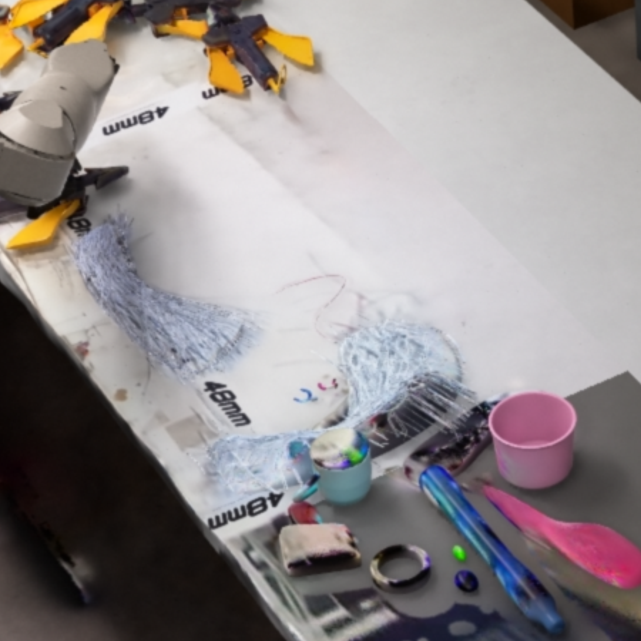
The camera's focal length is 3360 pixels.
closer: the pink tub at 542,416 or the toy at 76,12: The pink tub.
the point at 590,86 camera range: 4.8 m.
the point at 523,298 → the pink tub at 542,416 length: 0.3 m.
range to the point at 150,332: 4.5 m.
the point at 311,165 camera depth: 4.7 m.
the toy at 76,12 to the point at 596,77 dist: 0.8 m.
depth reading for the point at 362,244: 4.6 m.
